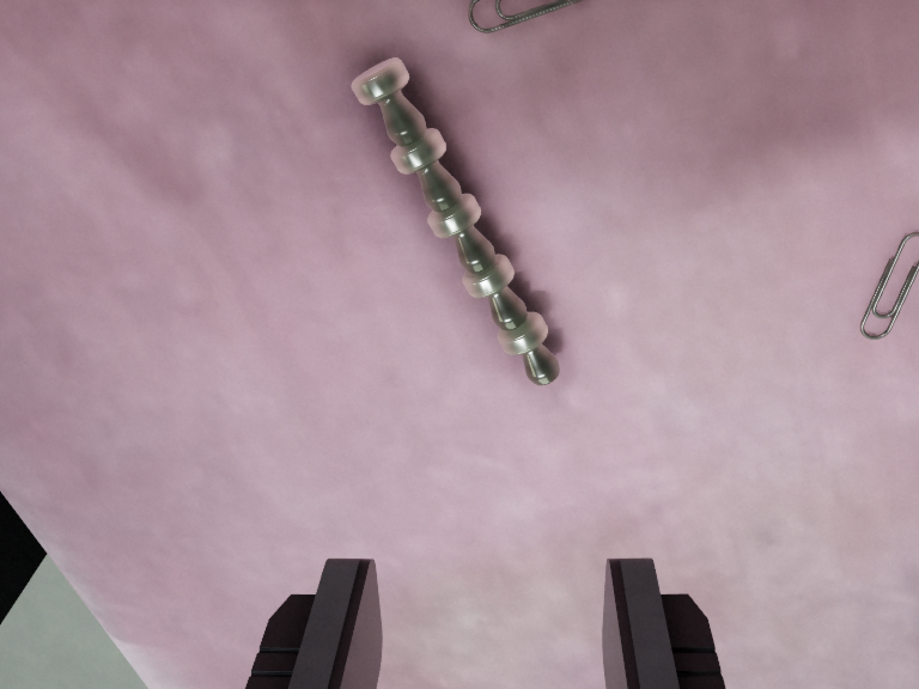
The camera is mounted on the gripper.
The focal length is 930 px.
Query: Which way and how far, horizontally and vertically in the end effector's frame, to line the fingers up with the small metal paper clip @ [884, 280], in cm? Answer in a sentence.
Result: The in-plane displacement from the gripper axis to the small metal paper clip @ [884, 280] amounts to 8.9cm right and 1.4cm up.
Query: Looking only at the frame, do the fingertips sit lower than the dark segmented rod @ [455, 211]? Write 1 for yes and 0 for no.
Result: 1.
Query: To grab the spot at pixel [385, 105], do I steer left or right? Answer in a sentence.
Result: Measured against the claw, the spot at pixel [385, 105] lies left.
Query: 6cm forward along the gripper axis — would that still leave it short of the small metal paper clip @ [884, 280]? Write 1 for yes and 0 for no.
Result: 1
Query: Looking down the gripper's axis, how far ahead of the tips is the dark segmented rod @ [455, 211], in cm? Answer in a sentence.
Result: Projected onto the approach axis, the distance from the fingertips to the dark segmented rod @ [455, 211] comes to 8.4cm.
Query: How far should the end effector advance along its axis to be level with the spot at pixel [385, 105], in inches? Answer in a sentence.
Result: The gripper's remaining advance to be level with the spot at pixel [385, 105] is 3.4in.
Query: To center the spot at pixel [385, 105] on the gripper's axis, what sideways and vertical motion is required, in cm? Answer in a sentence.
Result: The alignment correction needed for the spot at pixel [385, 105] in the gripper frame is 2.3cm left and 5.7cm up.
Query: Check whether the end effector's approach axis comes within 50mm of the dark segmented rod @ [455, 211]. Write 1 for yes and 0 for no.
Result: 1
